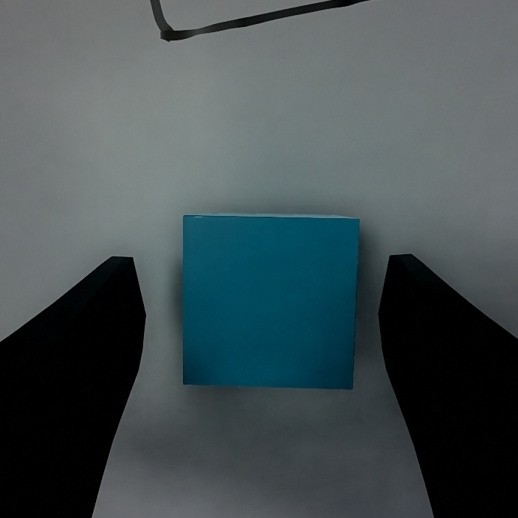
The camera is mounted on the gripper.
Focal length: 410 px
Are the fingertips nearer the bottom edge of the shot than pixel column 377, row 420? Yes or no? no
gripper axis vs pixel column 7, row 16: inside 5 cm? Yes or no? no
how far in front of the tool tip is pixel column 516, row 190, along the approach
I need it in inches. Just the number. 1.3
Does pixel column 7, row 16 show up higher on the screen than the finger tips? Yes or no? yes
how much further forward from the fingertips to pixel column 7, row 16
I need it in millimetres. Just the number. 62
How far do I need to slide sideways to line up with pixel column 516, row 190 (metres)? right by 0.080
